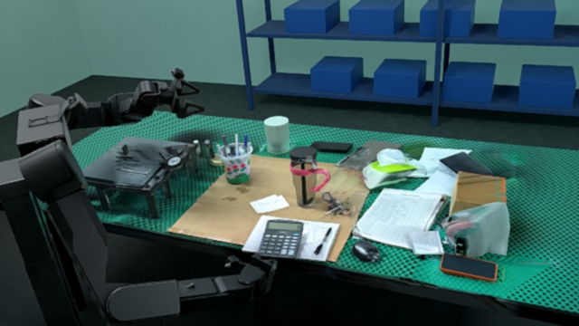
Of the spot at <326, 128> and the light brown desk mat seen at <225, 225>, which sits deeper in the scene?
spot at <326, 128>
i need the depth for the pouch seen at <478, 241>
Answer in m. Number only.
1.49
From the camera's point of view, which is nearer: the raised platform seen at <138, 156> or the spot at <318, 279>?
raised platform seen at <138, 156>
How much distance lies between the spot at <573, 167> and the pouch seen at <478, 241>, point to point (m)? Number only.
0.70
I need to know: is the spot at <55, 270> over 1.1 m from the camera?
yes
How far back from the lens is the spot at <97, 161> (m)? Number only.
1.95
